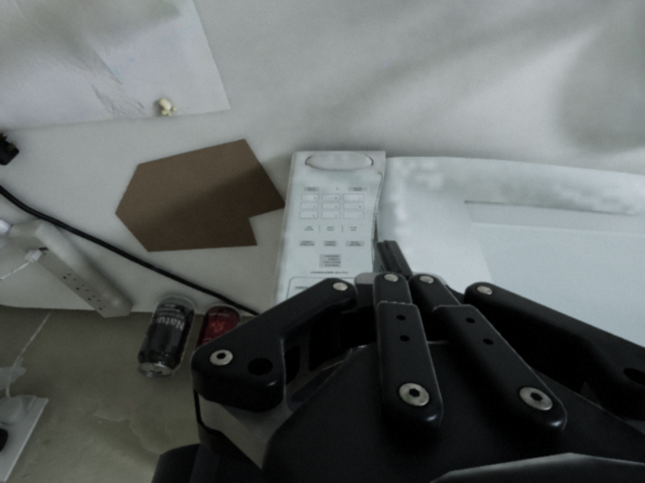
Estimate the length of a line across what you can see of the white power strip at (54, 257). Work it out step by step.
Physical span ≈ 20.9 cm
Edge pixels: (17, 222), (115, 316)
Apparent span = √((115 - 17)² + (316 - 222)²) = 136 px
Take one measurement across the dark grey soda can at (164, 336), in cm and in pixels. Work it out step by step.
Physical span ≈ 6.6 cm
Edge pixels: (146, 330), (187, 344)
Apparent span = √((187 - 146)² + (344 - 330)²) = 43 px
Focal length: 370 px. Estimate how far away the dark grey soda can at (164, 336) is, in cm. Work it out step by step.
Distance from the camera = focal length · physical span / apparent span = 370 · 6.6 / 43 = 56.8 cm
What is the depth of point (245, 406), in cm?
8.3
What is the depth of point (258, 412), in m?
0.083
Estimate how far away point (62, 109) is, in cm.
36.9
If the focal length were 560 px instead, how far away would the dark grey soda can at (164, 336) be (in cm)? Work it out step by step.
Distance from the camera = focal length · physical span / apparent span = 560 · 6.6 / 43 = 86.0 cm
